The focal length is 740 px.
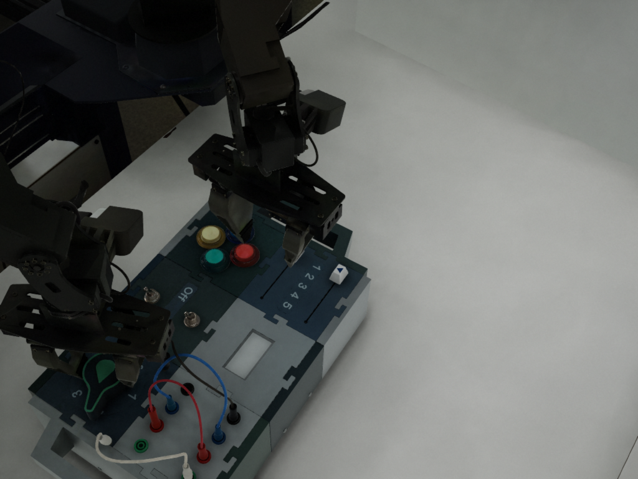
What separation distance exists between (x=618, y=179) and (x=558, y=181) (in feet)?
0.284

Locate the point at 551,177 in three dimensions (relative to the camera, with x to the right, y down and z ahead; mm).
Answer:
(325, -87, 1029)

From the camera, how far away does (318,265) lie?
0.826 metres

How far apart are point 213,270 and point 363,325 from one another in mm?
192

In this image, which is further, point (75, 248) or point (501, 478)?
point (501, 478)

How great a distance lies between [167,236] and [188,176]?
0.348 ft

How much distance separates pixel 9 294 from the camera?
2.157 feet

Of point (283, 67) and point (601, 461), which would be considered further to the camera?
point (601, 461)

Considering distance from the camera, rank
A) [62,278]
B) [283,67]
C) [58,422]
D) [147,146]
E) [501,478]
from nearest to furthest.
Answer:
[62,278] → [283,67] → [58,422] → [501,478] → [147,146]

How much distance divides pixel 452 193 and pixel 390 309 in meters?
0.210

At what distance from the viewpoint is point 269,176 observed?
0.661 metres

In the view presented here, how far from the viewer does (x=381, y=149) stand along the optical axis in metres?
1.054

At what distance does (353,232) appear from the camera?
37.78 inches

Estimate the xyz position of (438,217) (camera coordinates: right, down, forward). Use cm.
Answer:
(15.9, -2.9, 97.9)

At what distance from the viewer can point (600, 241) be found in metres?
0.961

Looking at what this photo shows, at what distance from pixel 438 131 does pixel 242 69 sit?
21.89 inches

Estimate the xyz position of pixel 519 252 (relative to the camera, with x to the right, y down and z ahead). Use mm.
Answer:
(258, 17, 946)

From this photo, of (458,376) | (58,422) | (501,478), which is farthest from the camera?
(458,376)

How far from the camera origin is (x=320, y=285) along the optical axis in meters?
0.810

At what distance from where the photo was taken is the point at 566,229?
97.2cm

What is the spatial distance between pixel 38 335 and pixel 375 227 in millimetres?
469

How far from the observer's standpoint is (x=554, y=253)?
0.947 meters

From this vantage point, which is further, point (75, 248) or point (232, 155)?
point (232, 155)
